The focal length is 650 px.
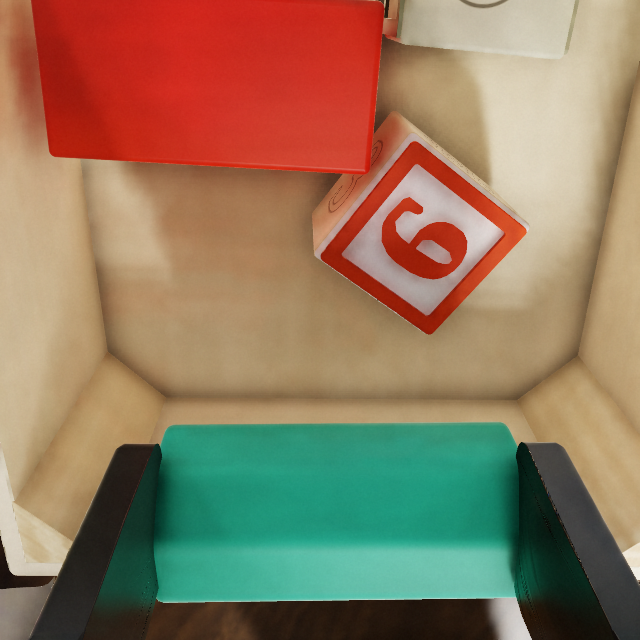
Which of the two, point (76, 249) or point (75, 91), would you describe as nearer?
point (75, 91)

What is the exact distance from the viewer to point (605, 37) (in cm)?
13.7

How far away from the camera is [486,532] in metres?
0.100

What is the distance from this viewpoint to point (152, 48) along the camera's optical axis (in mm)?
111

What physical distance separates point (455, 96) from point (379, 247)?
4.2 centimetres

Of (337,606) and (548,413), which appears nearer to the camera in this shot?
(548,413)

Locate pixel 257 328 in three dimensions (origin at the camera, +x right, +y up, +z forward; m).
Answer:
(-0.016, -0.002, 0.167)

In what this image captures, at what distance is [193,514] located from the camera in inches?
3.94

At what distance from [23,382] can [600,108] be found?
0.133 m

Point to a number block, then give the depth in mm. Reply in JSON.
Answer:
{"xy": [418, 253], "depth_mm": 126}

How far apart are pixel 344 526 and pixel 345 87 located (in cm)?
7.5

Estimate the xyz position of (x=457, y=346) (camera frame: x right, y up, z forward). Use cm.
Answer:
(3.6, -0.7, 16.9)

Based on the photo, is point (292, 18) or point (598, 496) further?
point (598, 496)

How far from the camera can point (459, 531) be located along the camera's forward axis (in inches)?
3.93

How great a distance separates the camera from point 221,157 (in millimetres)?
119

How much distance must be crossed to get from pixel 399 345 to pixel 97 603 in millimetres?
109

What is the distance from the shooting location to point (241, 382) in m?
0.174

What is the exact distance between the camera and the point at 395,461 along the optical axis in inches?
4.09
